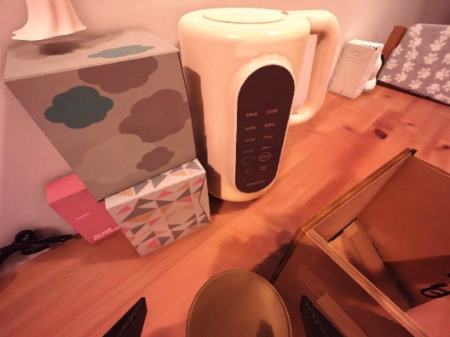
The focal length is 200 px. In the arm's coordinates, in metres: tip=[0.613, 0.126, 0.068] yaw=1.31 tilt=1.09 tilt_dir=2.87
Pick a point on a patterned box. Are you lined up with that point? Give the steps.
Patterned box: pixel (169, 217)
Where the gripper would land if lowered vertically: (224, 313)
Gap right in the picture ≈ -0.073 m
Gap up in the picture ≈ 0.114 m
Picture right, in the arm's axes = (cos(yaw), sin(yaw)) = (cos(1.31), sin(1.31)) = (0.258, 0.966)
Picture up, in the arm's axes = (-sin(yaw), cos(yaw)) = (-0.966, 0.258)
Move = gap right × picture right + gap up × picture up = -0.073 × (0.258, 0.966) + 0.114 × (-0.966, 0.258) = (-0.129, -0.041) m
Goal = tip + move = (0.613, 0.126) + (-0.129, -0.041) = (0.484, 0.085) m
Distance to move = √((-0.129)² + (-0.041)²) = 0.135 m
Lined up (within 0.02 m)? 0.135 ≥ 0.02, so no
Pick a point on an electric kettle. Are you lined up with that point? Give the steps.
Electric kettle: pixel (217, 45)
Where the gripper would land if lowered vertically: (224, 313)
Gap right in the picture ≈ -0.008 m
Gap up in the picture ≈ 0.181 m
Picture right, in the arm's axes = (cos(yaw), sin(yaw)) = (cos(1.31), sin(1.31)) = (0.258, 0.966)
Picture up, in the arm's axes = (-sin(yaw), cos(yaw)) = (-0.966, 0.258)
Move = gap right × picture right + gap up × picture up = -0.008 × (0.258, 0.966) + 0.181 × (-0.966, 0.258) = (-0.177, 0.039) m
Goal = tip + move = (0.613, 0.126) + (-0.177, 0.039) = (0.436, 0.165) m
Distance to move = √((-0.177)² + 0.039²) = 0.181 m
Lined up (within 0.02 m)? 0.181 ≥ 0.02, so no
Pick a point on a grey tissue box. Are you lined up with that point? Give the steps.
Grey tissue box: pixel (130, 137)
Where the gripper would land if lowered vertically: (224, 313)
Gap right in the picture ≈ -0.089 m
Gap up in the picture ≈ 0.128 m
Picture right, in the arm's axes = (cos(yaw), sin(yaw)) = (cos(1.31), sin(1.31)) = (0.258, 0.966)
Picture up, in the arm's axes = (-sin(yaw), cos(yaw)) = (-0.966, 0.258)
Move = gap right × picture right + gap up × picture up = -0.089 × (0.258, 0.966) + 0.128 × (-0.966, 0.258) = (-0.147, -0.053) m
Goal = tip + move = (0.613, 0.126) + (-0.147, -0.053) = (0.466, 0.073) m
Distance to move = √((-0.147)² + (-0.053)²) = 0.156 m
Lined up (within 0.02 m)? 0.156 ≥ 0.02, so no
